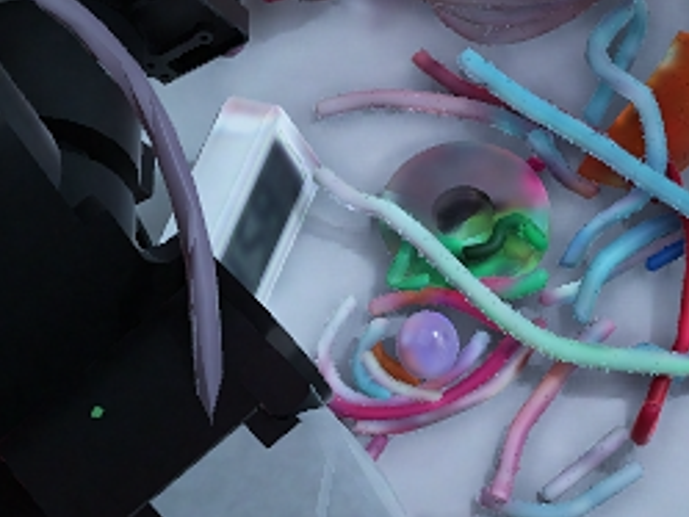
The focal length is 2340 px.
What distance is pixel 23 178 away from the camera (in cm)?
54.8

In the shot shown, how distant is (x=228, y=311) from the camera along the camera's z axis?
566 millimetres

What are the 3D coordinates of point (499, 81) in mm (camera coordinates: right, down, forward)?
(51, -58, 763)

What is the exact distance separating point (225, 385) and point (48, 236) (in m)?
0.06

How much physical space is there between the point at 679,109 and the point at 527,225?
0.230ft

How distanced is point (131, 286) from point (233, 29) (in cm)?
11.3

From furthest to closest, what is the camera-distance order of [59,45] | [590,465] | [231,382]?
[590,465]
[59,45]
[231,382]

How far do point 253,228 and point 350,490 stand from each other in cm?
24.3

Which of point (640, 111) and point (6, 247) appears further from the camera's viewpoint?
point (640, 111)

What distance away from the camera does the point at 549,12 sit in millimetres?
787

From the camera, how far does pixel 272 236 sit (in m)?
0.77

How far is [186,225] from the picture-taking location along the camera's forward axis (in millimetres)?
567

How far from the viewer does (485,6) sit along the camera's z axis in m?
0.79

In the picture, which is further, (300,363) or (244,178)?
(244,178)

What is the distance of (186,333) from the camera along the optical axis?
1.861ft

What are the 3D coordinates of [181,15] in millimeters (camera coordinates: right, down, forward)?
(-47, -70, 669)

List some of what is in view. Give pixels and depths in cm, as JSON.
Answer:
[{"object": "multicoloured coiled ornament", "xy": [433, 335], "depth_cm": 73.6}, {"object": "light blue bent cord", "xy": [632, 239], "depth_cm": 74.5}]

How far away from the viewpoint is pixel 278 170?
762mm
